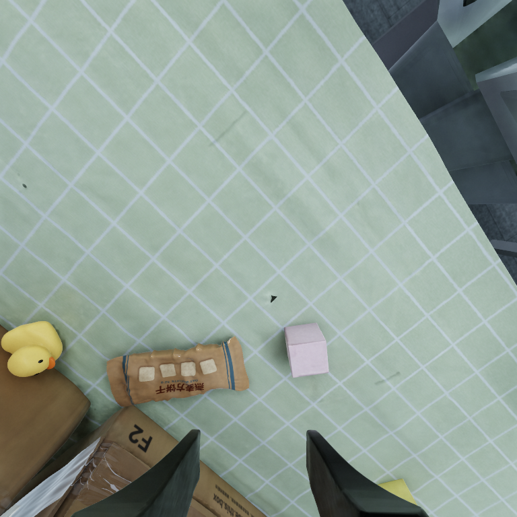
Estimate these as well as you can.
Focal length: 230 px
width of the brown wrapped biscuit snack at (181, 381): 5.4 cm
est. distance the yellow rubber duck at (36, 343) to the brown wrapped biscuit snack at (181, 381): 14.1 cm
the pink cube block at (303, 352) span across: 3.5 cm
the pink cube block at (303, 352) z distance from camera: 20.7 cm
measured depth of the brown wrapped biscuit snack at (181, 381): 23.5 cm
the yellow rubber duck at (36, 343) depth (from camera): 21.8 cm
